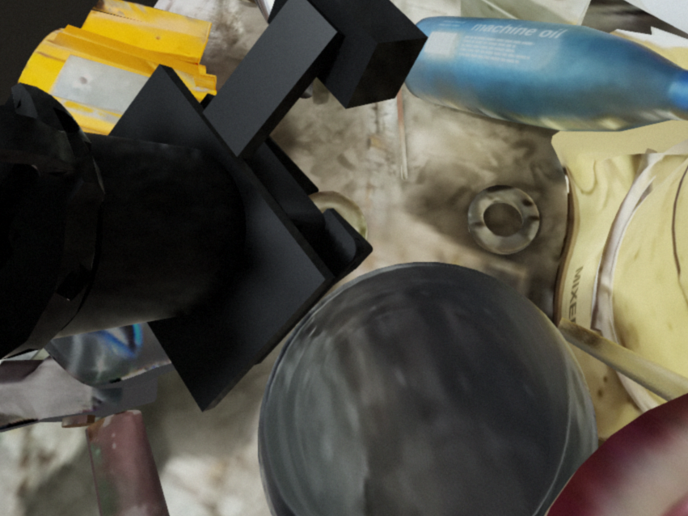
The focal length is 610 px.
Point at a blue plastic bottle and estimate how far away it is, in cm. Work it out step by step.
Position in the image: (512, 87)
Edges: (534, 126), (553, 22)
Size in the image = √((553 − 534)² + (126 − 22)²) = 106 px
Real size ≈ 8.0 cm
Distance from the camera = focal length × real size / size in the image = 610 × 8.0 / 106 = 46.0 cm
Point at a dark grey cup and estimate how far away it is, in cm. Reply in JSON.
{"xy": [391, 391], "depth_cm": 33.9}
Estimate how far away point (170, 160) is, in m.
0.18
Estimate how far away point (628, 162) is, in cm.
43.2
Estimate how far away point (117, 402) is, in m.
0.44
